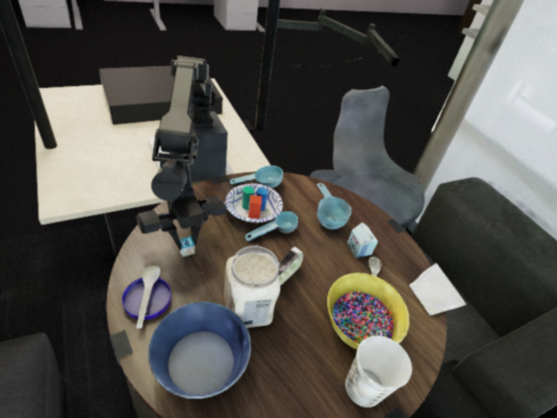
**How much more distant than the blue bowl at (185,340) is the white napkin at (432,295)?
(a) 0.152 m
(b) 0.257 m**
a

**what is distance of the yellow bowl at (359,282) to the camera
(a) 0.842 m
(b) 1.659 m**
a

**Is the tub at (381,359) nearer to the point the photo was taken from than the light blue measuring cup at (338,217)?
(a) No
(b) Yes**
b

**In three-dimensional space, how far apart are the spot at (389,305) and the large clear jar at (251,300)?
(a) 0.211 m
(b) 0.320 m**
b

**How long would a straight line from the blue bowl at (185,340) to the white napkin at (432,295) be?
(a) 0.574 m
(b) 0.258 m
(c) 0.385 m**
a

**Find the distance between the large clear jar at (251,300) and the camera.
(a) 0.232 m
(b) 0.702 m
(c) 0.404 m**
b

**I want the one farther from the camera, the spot at (150,87) or the spot at (191,319).
(a) the spot at (150,87)
(b) the spot at (191,319)**
a

**What distance separates the yellow bowl at (359,282) from the light blue measuring cup at (338,217)?
(a) 0.245 m
(b) 0.441 m**
a

